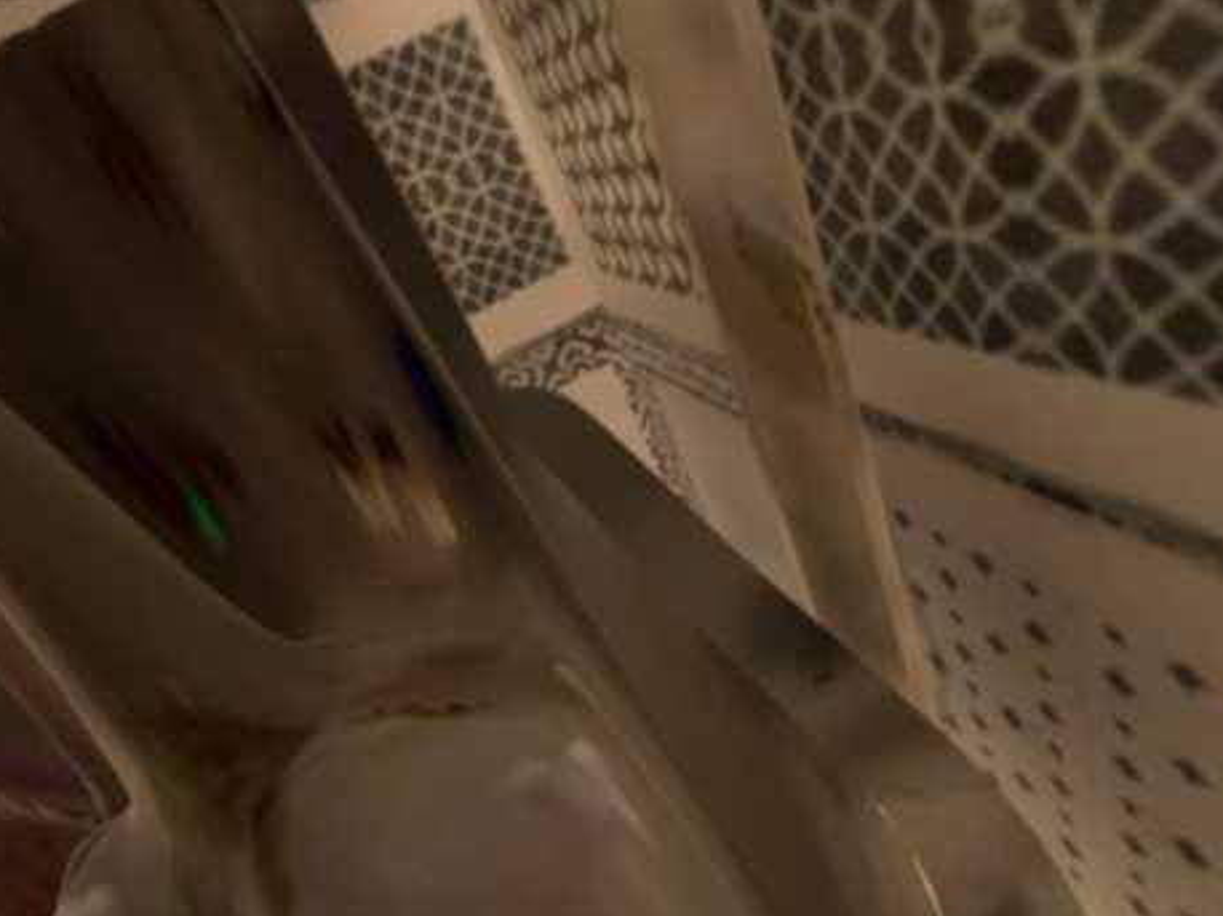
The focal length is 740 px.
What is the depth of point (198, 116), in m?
0.079
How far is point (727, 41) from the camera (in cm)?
9.2
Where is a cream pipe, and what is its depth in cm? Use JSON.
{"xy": [815, 455], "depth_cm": 12.0}
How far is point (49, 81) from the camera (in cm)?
8.1
